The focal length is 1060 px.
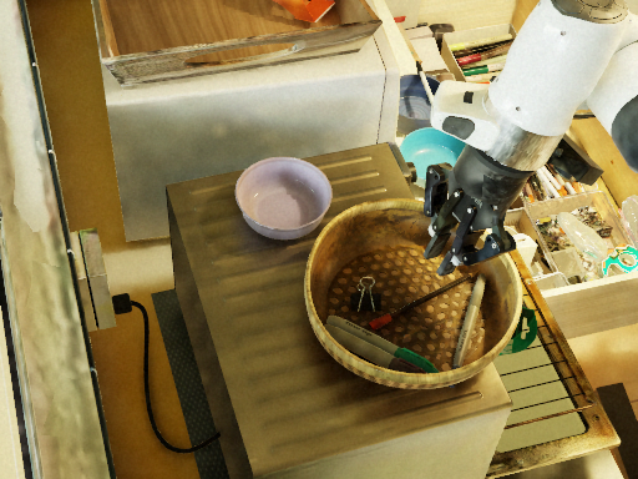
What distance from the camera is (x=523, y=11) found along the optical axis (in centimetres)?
219.5

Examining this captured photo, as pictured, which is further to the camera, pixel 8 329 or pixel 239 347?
pixel 239 347

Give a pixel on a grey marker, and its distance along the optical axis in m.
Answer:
(460, 351), 1.183 m

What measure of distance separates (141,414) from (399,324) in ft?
1.348

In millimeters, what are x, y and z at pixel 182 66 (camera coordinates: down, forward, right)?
(-220, 1351, -174)

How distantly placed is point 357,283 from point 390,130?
0.335 m

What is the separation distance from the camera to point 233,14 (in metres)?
1.461

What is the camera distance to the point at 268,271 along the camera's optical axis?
1.260 m

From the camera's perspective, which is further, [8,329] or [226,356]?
[226,356]

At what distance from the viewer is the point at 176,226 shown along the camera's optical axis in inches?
52.11

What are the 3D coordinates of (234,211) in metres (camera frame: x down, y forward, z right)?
(-0.035, 1.316, -0.104)

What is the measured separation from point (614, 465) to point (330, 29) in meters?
0.686

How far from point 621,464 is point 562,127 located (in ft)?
4.944

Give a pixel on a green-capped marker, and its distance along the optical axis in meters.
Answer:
(365, 334), 1.184 meters

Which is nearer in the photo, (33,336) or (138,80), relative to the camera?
(33,336)

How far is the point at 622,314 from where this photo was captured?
5.852 ft

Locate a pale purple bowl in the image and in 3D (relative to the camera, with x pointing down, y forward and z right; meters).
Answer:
(278, 211), at (-0.035, 1.315, -0.050)

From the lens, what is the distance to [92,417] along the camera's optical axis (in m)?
1.041

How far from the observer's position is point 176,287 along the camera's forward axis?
4.912 ft

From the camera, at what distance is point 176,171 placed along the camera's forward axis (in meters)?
1.471
